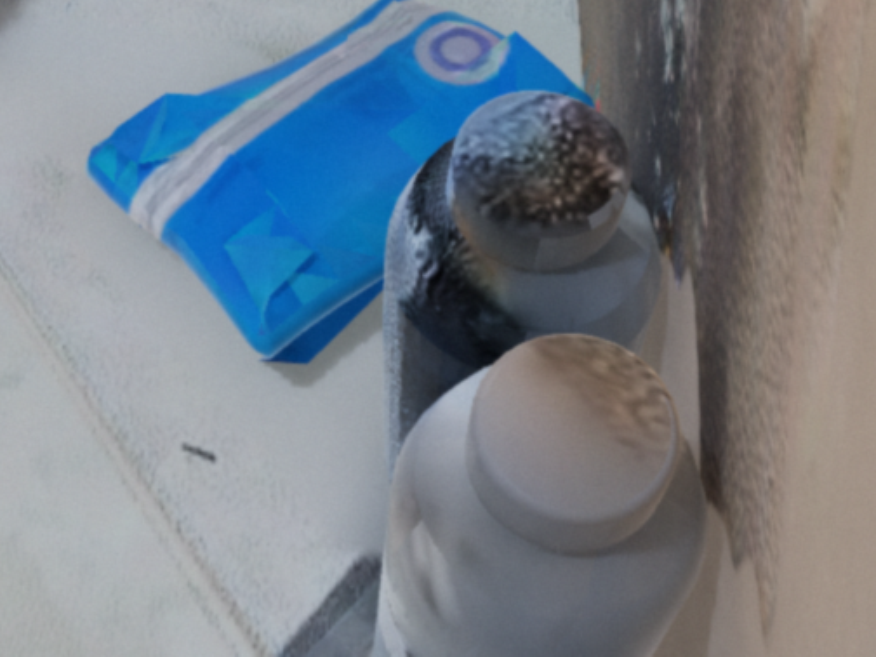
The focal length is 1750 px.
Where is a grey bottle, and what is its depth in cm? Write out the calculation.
Pixel: (532, 530)
Opposite edges: (389, 495), (705, 495)
Span in pixels = 705 - 389 = 316 px
Physical span ≈ 8.4 cm
Depth = focal length * physical span / span in pixels = 1750 * 8.4 / 316 = 46.5 cm
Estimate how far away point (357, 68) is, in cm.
73.0
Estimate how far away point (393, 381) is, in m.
0.60
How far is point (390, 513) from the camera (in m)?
0.48
